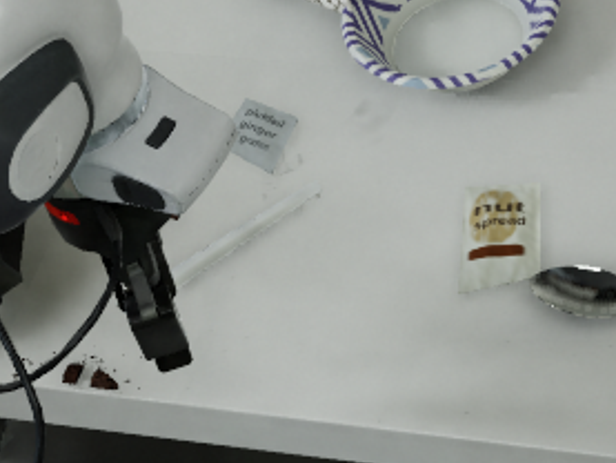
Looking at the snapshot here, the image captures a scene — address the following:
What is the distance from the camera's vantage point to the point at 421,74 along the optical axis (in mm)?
2062

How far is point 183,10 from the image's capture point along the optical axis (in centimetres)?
215.7

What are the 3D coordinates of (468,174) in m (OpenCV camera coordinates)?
(0.107, -0.038, 1.993)

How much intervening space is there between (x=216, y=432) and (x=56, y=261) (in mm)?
180

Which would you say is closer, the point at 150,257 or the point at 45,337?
the point at 150,257

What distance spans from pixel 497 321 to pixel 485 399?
6.3cm

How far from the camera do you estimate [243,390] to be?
1.91 m

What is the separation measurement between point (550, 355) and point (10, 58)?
48.0 cm

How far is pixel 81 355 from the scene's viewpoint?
196.0 cm

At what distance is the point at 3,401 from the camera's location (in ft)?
6.49

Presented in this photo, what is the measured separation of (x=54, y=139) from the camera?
1.56 metres

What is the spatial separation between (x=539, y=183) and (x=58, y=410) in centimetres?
35.0

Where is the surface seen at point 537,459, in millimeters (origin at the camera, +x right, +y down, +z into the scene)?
(142, 141, 1843)

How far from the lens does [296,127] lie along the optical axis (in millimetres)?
2055

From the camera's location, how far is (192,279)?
1.98m
